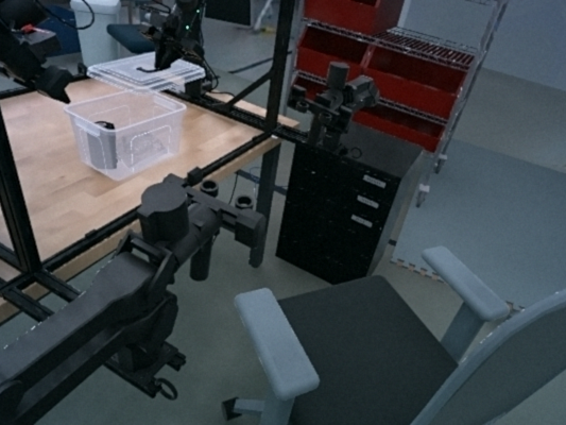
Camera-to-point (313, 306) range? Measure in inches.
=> 45.6
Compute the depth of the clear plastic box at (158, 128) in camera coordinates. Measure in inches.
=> 42.5
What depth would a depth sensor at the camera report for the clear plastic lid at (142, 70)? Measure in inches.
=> 42.5
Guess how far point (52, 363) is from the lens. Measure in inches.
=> 17.8
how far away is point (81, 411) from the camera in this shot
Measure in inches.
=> 51.8
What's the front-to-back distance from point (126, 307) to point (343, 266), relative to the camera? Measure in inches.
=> 51.7
